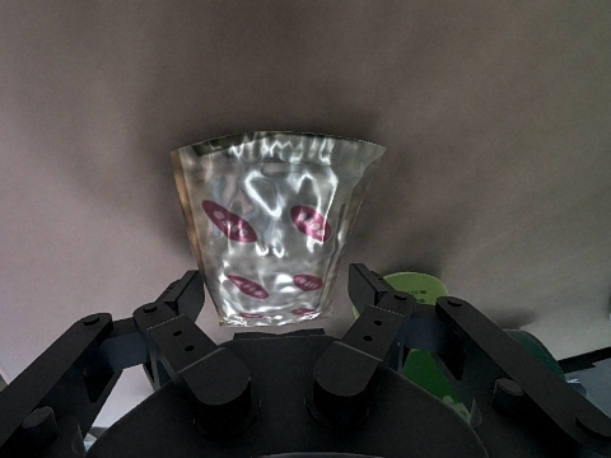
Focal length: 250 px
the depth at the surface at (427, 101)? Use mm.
97 mm.
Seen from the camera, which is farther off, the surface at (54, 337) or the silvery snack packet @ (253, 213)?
The surface at (54, 337).
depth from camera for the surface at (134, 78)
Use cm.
8 cm.
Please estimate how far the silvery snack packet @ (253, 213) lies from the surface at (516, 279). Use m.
0.22 m.
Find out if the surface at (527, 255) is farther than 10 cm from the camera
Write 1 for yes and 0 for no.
1
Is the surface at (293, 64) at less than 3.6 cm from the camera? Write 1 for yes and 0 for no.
0
